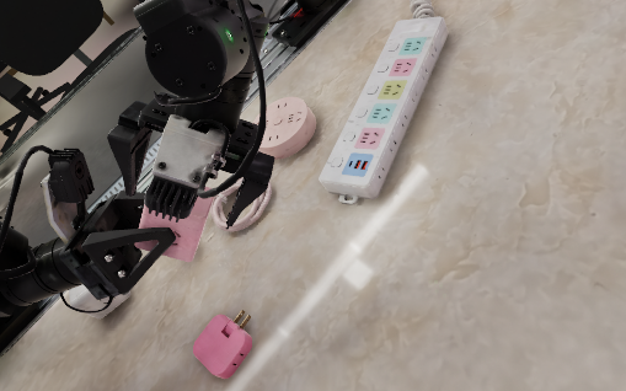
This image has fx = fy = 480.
distance camera to pixel (454, 65)	656 millimetres
farther object (the white long power strip @ (385, 108) | pixel (316, 36))	pixel (316, 36)
camera distance difference the bright pink plug adapter @ (234, 349) vs pixel (208, 164)	173 millimetres
viewer distance to pixel (206, 371)	569 millimetres
pixel (249, 293)–pixel (619, 223) distance	416 millimetres
pixel (249, 293) camera depth	604 millimetres
sensor-to-pixel (606, 279) distance	418 millimetres
pixel (619, 223) depth	439 millimetres
